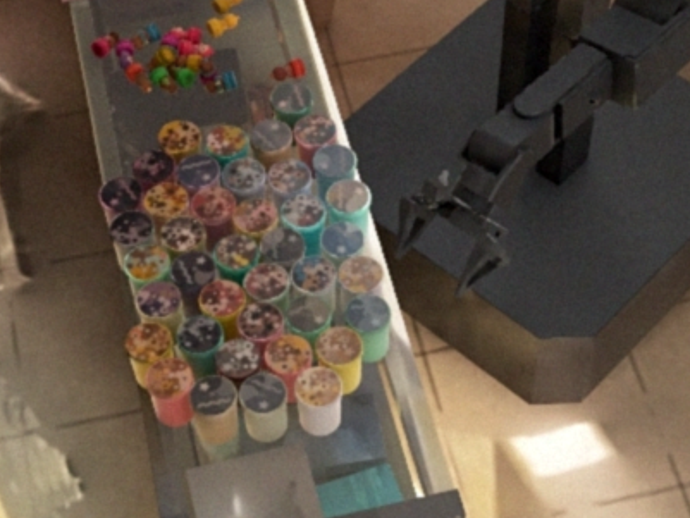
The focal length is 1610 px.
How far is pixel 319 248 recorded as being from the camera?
71.44 inches

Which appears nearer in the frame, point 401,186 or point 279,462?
point 279,462

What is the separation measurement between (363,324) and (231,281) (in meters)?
0.154

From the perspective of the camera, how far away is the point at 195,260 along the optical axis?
1745 mm

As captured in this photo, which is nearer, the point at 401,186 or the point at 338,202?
the point at 338,202

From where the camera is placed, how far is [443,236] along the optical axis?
8.833 feet

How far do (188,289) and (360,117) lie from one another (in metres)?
1.171

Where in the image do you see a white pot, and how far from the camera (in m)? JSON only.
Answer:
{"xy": [320, 427], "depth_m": 1.674}

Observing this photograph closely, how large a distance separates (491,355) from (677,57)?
0.784 meters

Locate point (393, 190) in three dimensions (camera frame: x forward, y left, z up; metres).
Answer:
(2.752, -0.082, 0.118)

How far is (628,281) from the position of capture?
2631 mm

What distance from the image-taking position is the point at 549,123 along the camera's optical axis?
1.994m

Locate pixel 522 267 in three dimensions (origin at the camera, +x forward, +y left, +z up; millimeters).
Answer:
(2652, -292, -14)

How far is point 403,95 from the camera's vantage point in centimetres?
287.6

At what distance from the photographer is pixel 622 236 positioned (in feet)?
8.807

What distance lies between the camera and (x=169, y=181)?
1.818 m

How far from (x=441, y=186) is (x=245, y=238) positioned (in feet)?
0.910

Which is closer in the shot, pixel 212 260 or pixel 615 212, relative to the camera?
pixel 212 260
